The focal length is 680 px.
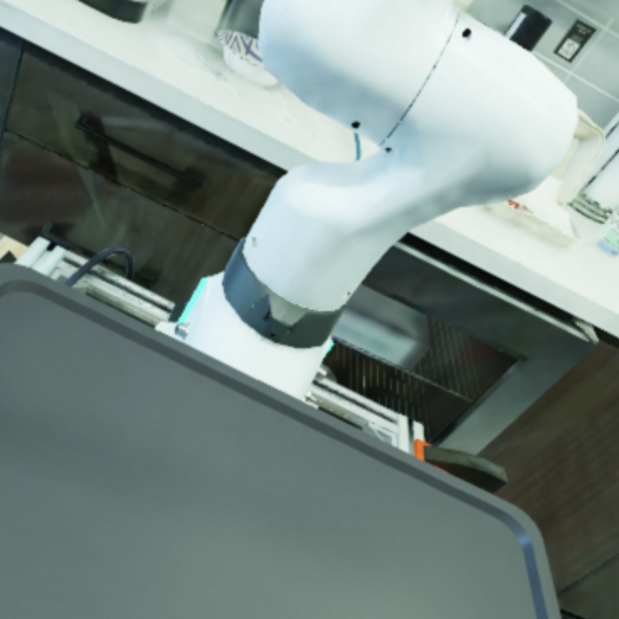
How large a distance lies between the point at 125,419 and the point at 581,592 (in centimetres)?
166.0

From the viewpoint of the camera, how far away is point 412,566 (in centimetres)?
44.4

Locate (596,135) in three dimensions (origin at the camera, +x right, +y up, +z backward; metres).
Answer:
(0.554, 0.338, -1.411)

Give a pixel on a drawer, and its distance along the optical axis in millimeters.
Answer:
[103,145], 1098 millimeters

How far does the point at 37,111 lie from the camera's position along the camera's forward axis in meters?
1.07

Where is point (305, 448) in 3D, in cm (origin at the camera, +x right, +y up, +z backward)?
(-0.4, -9.8, -47.6)

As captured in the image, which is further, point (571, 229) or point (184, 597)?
point (571, 229)

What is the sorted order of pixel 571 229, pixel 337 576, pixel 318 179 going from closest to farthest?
pixel 337 576
pixel 318 179
pixel 571 229

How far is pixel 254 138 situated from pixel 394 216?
58.3cm

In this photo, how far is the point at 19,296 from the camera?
1.452ft

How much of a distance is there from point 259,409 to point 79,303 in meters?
0.15

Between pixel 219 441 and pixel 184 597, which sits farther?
pixel 219 441

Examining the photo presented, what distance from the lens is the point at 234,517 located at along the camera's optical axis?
0.40 meters

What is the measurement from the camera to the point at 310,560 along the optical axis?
40.3 centimetres

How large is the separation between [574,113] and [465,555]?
12.81 inches

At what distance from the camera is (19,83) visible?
1.04 meters

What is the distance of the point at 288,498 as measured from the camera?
1.417ft

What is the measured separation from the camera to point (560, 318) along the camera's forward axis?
4.112ft
